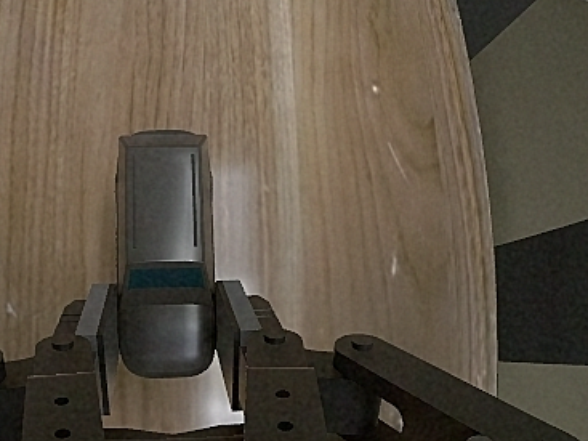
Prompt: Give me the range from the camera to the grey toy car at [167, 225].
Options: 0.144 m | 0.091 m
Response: 0.144 m

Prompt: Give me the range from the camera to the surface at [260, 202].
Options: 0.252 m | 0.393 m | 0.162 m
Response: 0.252 m

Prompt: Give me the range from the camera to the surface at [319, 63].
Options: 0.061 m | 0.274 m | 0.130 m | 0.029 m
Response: 0.274 m

